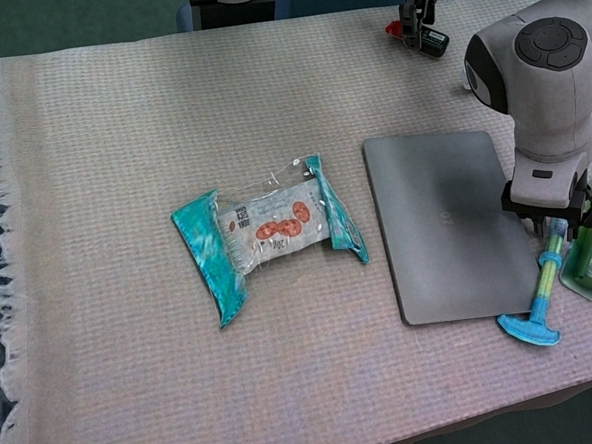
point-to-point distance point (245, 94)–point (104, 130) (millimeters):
231
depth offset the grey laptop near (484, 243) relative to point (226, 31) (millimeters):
-171
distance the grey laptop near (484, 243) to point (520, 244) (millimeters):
54
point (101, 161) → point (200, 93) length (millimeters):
196
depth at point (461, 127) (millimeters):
927
